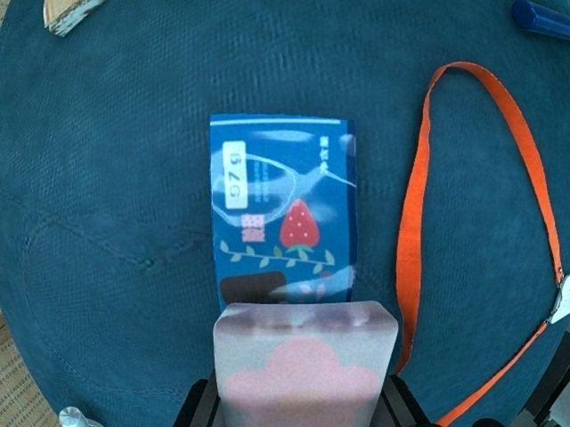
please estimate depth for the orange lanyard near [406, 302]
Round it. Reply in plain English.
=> Looks like 0.13 m.
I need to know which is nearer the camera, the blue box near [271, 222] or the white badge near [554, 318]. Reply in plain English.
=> The nearer one is the blue box.
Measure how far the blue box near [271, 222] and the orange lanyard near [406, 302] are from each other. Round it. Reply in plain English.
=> 0.09 m or so.
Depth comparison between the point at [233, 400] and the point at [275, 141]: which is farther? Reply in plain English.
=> It would be the point at [275, 141].
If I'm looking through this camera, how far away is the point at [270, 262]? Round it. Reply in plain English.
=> 0.09 m or so.
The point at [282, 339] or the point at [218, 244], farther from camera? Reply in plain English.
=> the point at [218, 244]
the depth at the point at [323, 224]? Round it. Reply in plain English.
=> Roughly 0.09 m from the viewpoint.
